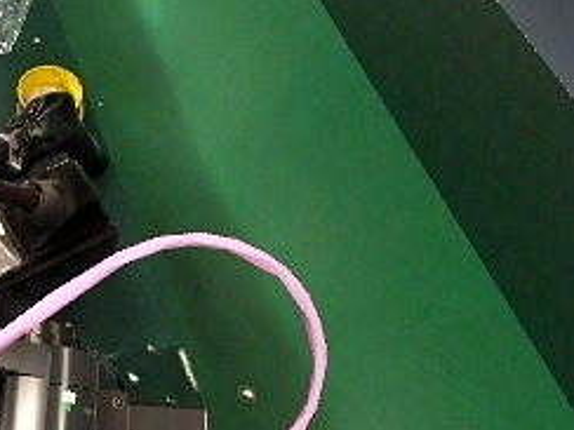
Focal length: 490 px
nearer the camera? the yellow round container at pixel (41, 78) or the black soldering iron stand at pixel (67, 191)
black soldering iron stand
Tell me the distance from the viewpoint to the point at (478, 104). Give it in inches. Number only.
36.6
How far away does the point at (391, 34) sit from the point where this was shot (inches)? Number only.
37.1
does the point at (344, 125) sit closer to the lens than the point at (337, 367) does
no
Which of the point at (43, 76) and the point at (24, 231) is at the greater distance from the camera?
point at (43, 76)
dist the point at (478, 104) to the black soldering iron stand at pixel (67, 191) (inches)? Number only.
28.0
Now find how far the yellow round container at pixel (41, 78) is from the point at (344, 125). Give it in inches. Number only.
17.2
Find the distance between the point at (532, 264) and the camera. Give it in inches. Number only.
31.5
